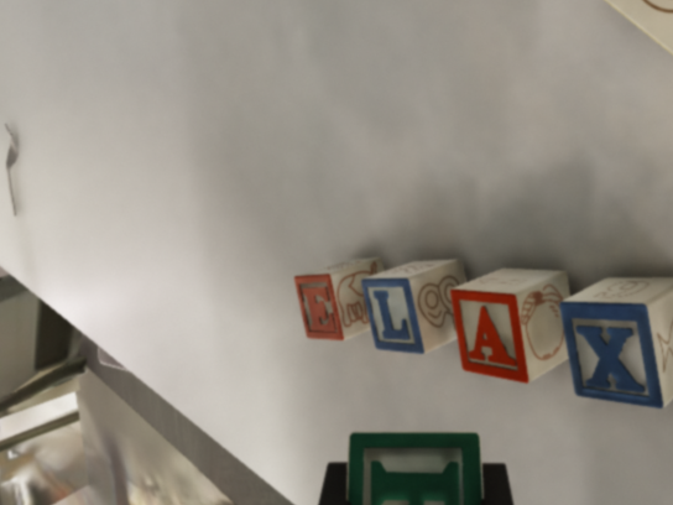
1. Are my fingertips within 0.16 meters of the wooden block seen at (x=651, y=327)?
yes
